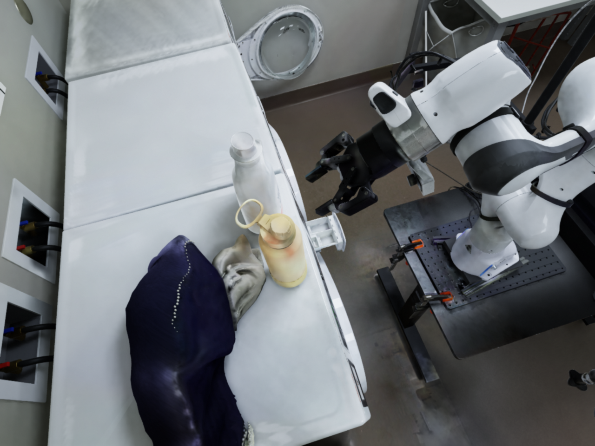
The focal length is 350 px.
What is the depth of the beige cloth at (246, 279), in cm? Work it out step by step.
Actual span ≈ 10.4 cm
Edges: (225, 287), (265, 273)
Span in the image = √((265 − 225)² + (287 − 273)²) = 42 px
Distance from the camera = focal length × actual span / span in the image = 350 × 10.4 / 42 = 86.7 cm
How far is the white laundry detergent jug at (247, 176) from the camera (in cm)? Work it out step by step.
Actual span ≈ 9.7 cm
Edges: (232, 180), (273, 170)
Span in the image = √((273 − 232)² + (180 − 170)²) = 42 px
Distance from the camera = focal length × actual span / span in the image = 350 × 9.7 / 42 = 80.8 cm
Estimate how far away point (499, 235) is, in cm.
101.3
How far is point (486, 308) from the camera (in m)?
1.19
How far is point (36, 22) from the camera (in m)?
1.49
